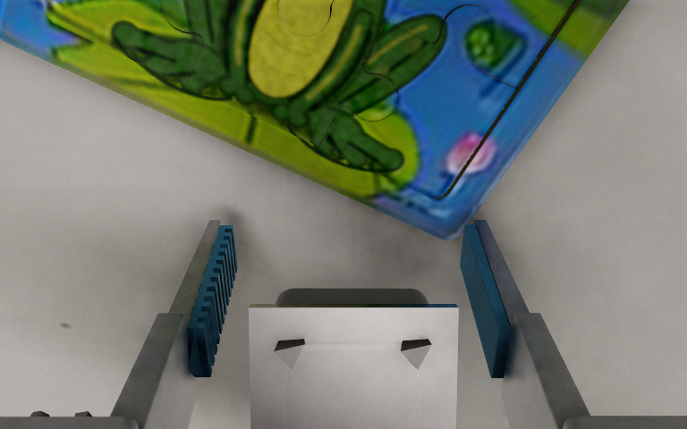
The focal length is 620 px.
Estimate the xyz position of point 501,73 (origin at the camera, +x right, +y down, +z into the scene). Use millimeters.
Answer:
(44, -39, 175)

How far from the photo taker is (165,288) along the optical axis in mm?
221

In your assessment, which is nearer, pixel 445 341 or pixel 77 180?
pixel 445 341

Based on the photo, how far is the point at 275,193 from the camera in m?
0.201

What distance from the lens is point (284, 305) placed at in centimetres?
8.2

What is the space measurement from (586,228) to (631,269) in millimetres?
25

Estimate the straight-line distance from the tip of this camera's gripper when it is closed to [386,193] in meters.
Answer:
0.020

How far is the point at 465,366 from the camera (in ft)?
0.782

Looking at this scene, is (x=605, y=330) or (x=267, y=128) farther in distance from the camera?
(x=605, y=330)

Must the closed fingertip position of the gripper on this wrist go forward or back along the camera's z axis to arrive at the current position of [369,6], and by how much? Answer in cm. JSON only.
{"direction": "back", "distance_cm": 2.6}

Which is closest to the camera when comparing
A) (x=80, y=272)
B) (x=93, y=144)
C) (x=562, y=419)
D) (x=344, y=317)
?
(x=344, y=317)

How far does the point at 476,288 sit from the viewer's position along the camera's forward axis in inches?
6.74

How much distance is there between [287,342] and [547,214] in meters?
0.145

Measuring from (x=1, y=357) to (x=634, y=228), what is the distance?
234 millimetres

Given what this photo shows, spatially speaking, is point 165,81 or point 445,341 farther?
point 165,81

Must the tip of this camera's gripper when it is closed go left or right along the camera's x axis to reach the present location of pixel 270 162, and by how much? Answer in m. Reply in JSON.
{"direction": "left", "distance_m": 0.024}

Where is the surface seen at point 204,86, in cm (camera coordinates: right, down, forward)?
(-4.0, -3.6, 17.7)

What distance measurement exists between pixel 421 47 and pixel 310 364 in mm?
114

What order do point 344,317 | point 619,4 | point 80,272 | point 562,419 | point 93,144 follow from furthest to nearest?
point 80,272, point 93,144, point 619,4, point 562,419, point 344,317

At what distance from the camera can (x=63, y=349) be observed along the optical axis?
236mm

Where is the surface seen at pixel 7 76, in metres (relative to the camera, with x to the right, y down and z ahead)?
(-0.098, -0.040, 0.182)

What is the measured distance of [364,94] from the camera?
178 millimetres

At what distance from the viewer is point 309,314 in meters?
0.080

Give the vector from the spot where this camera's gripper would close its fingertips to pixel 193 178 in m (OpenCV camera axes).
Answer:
(-0.049, -0.021, 0.006)

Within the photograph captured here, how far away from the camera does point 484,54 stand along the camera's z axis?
17.2 centimetres

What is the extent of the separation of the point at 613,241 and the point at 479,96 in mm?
74

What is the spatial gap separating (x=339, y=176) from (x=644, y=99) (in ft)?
0.304
